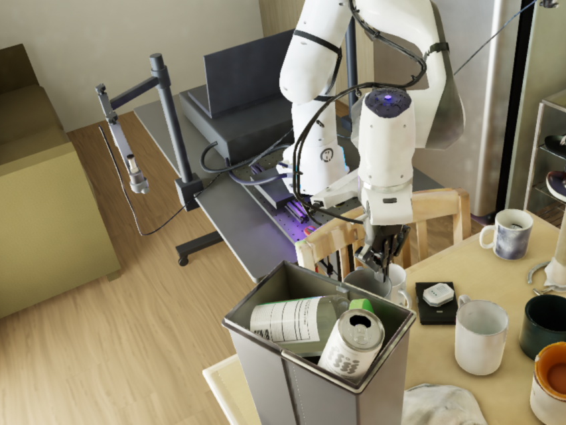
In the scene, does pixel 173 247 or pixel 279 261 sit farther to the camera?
pixel 173 247

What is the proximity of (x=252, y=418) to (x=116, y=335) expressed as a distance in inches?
56.12

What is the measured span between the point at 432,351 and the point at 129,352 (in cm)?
146.8

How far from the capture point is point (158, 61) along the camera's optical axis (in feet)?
4.741

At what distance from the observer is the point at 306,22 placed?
124.9cm

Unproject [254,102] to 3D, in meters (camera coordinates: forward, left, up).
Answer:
(1.911, 0.098, 0.375)

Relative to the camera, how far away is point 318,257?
1.296m

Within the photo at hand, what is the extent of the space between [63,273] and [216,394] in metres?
1.566

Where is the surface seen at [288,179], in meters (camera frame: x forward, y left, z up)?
(1.566, -0.016, 0.092)

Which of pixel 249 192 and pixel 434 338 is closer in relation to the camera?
pixel 434 338

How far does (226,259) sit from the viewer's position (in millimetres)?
2627

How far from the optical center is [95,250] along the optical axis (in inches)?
96.40

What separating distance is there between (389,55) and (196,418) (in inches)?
69.03

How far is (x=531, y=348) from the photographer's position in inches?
42.15

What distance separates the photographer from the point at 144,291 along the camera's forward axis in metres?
2.512

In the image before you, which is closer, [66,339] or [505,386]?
[505,386]

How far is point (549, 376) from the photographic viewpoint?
97.3cm
